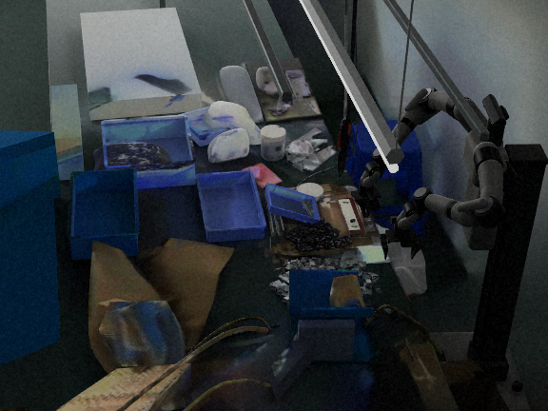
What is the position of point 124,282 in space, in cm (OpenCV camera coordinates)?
(-52.6, 26.9, 359.0)

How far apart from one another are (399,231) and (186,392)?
2.917 ft

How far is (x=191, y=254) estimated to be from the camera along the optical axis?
3.83 metres

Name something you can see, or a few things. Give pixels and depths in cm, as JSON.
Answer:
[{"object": "box", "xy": [320, 329], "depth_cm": 328.9}, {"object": "large blue tray", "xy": [225, 196], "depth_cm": 414.9}, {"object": "dark blue crate", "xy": [116, 202], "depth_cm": 409.5}]

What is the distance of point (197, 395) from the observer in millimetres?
3246

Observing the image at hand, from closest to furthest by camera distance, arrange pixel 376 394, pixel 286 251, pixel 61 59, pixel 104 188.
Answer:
pixel 376 394 < pixel 286 251 < pixel 104 188 < pixel 61 59

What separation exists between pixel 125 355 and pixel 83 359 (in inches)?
7.40

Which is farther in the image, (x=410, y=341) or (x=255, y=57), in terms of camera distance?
(x=255, y=57)

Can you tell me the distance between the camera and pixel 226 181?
13.800 feet

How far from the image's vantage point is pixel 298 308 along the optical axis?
356.3 centimetres

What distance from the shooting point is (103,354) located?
3287mm

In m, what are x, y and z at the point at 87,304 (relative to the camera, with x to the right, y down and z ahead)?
(-0.655, 0.349, 3.586)

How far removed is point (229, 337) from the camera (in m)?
3.46

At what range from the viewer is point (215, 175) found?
4.18 metres

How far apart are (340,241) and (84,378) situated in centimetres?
113.1

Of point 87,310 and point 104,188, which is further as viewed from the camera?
point 104,188

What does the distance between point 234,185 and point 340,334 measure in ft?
3.63

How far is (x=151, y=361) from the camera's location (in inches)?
128.34
